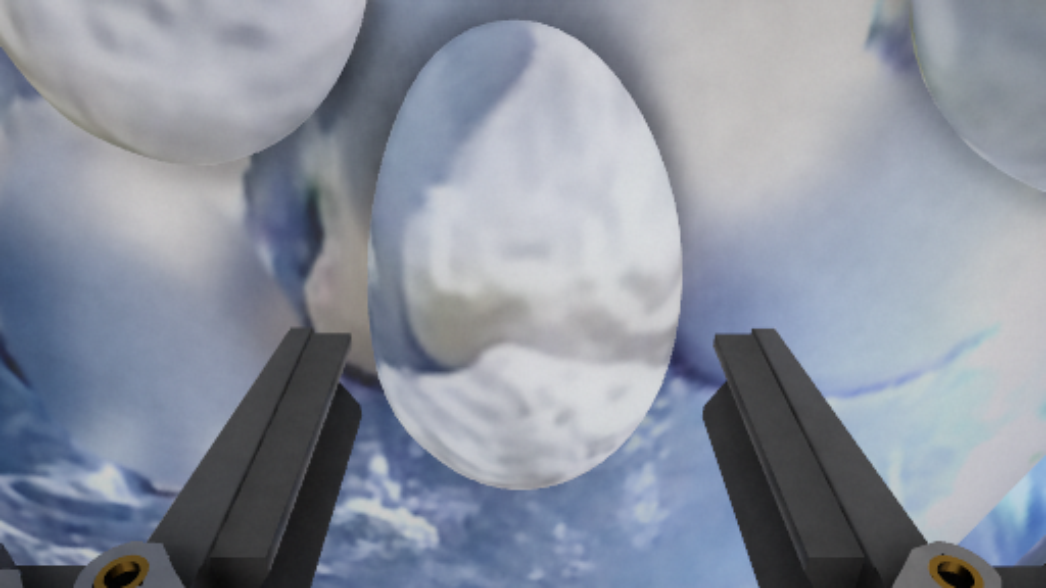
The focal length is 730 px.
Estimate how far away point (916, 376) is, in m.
0.202
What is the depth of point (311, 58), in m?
0.144
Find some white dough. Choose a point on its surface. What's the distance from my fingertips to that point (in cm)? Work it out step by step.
Where the fingertips would meet: pixel (532, 347), depth ≈ 16.0 cm
White dough: pixel (509, 252), depth ≈ 15.9 cm
Ahead = object depth - fingertip depth = 15.9 - 16.0 = -0.1 cm
Right of the fingertips ≈ -0.5 cm
Down from the fingertips ≈ -2.1 cm
Total distance = sqrt(ahead^2 + right^2 + down^2) = sqrt((-0.1)^2 + (-0.5)^2 + (-2.1)^2) = 2.2 cm
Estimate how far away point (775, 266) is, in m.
0.185
